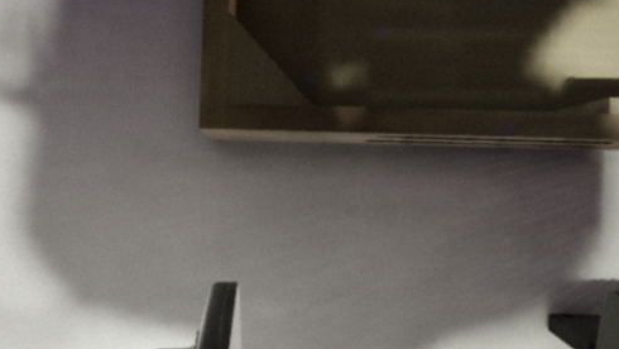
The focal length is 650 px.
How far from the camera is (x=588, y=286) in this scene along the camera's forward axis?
0.273m

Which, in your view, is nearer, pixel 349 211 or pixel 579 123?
pixel 579 123

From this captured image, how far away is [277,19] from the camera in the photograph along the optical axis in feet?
0.863

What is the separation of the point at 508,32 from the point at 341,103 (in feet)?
0.244

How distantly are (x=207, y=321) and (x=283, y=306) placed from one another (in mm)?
134

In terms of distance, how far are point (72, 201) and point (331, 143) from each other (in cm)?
10.8

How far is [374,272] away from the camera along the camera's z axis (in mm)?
267

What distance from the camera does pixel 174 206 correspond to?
26.1 centimetres

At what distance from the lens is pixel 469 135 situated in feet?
0.716

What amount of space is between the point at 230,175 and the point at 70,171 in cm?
6.5

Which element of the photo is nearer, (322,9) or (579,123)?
(579,123)

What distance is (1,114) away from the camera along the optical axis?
0.840 ft

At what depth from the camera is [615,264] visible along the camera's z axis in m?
0.274

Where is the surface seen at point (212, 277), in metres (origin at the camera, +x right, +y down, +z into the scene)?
(-0.039, 0.042, 0.262)

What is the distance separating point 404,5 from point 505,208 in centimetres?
9.3

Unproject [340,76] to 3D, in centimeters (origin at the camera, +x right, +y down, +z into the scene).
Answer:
(1.3, -4.0, 26.4)

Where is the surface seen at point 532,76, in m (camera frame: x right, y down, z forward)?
(0.091, -0.040, 0.270)

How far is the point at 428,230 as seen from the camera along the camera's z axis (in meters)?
0.269

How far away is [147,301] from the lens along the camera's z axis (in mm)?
259

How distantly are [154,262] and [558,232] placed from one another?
166 mm
